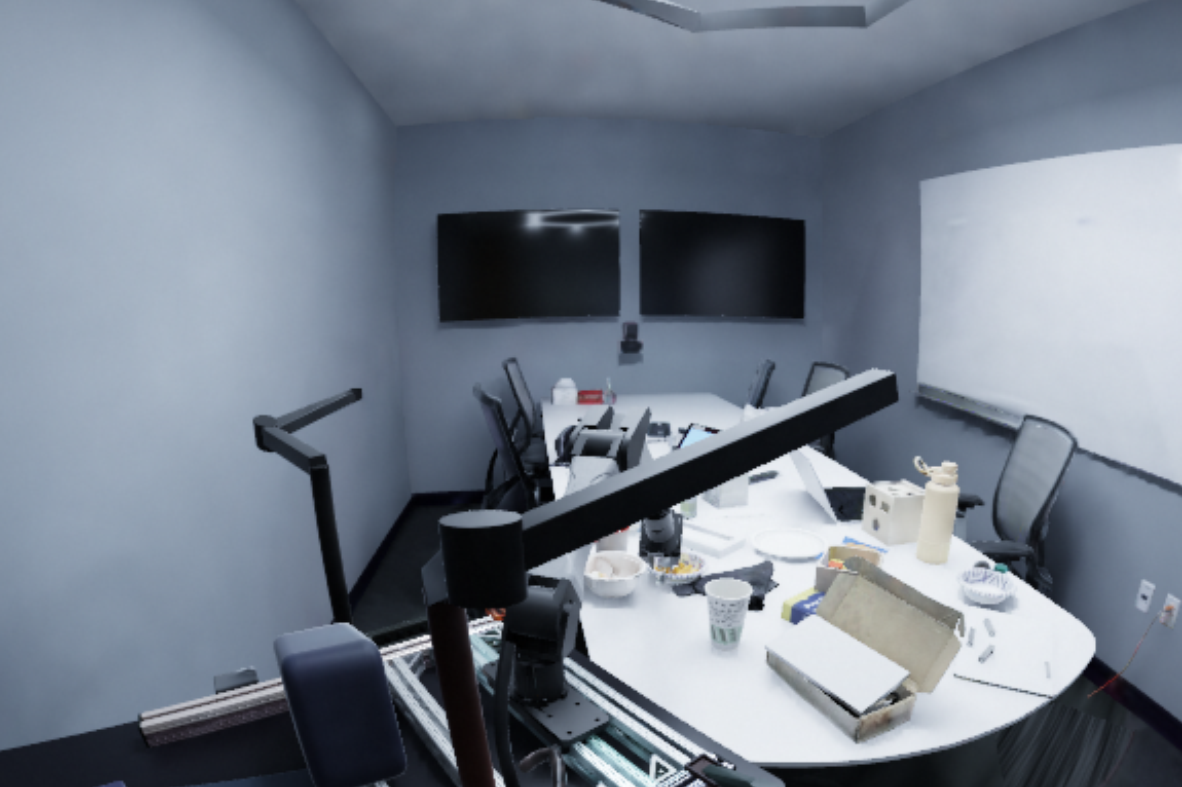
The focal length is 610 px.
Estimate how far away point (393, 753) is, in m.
0.571
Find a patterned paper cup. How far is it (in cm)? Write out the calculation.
Pixel: (722, 592)
Edges: (728, 579), (728, 651)
Size in pixels = 651 − 579 = 72 px
Physical size ≈ 13.7 cm
Depth = focal length × physical size / size in pixels = 610 × 13.7 / 72 = 116.1 cm
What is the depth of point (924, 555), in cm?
141.4
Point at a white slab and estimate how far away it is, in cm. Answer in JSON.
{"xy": [810, 656], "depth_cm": 94.1}
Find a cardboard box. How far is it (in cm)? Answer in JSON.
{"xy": [870, 603], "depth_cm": 100.3}
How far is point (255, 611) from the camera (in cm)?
171.6
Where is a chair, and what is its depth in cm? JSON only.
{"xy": [1024, 502], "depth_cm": 200.1}
